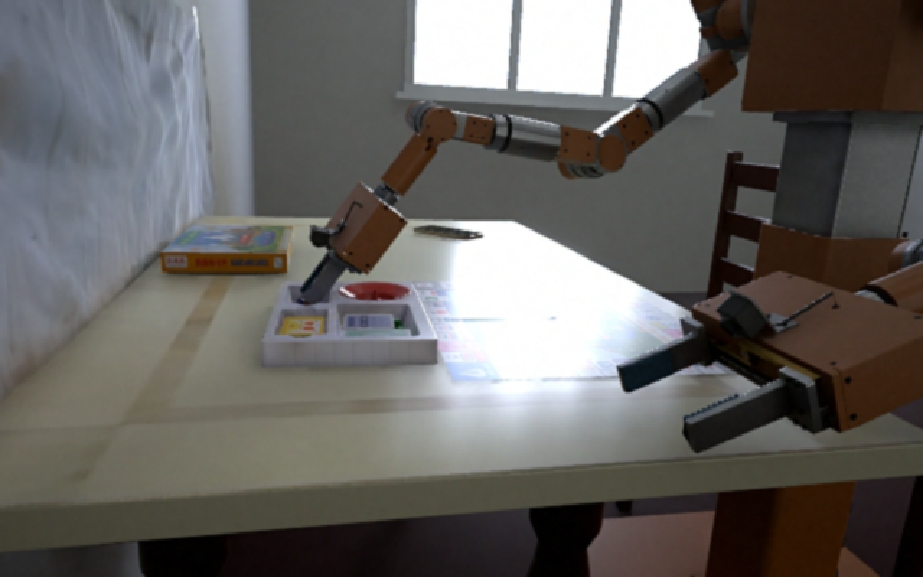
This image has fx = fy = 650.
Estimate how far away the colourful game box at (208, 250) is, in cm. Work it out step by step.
Physical size ≈ 21.2 cm
Edge pixels: (163, 250), (292, 250)
Size in pixels = 292 - 163 = 129 px
Depth = focal length · physical size / size in pixels = 650 · 21.2 / 129 = 106.8 cm
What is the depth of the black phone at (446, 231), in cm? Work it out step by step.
Physical size ≈ 16.5 cm
Edge pixels: (418, 227), (481, 237)
Size in pixels = √((481 - 418)² + (237 - 227)²) = 64 px
Depth = focal length · physical size / size in pixels = 650 · 16.5 / 64 = 167.6 cm
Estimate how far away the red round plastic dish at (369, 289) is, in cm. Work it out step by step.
Physical size ≈ 10.1 cm
Edge pixels: (339, 291), (411, 291)
Size in pixels = 411 - 339 = 72 px
Depth = focal length · physical size / size in pixels = 650 · 10.1 / 72 = 91.2 cm
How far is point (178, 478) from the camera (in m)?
0.486
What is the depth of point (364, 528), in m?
1.673
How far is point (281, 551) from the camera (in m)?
1.568
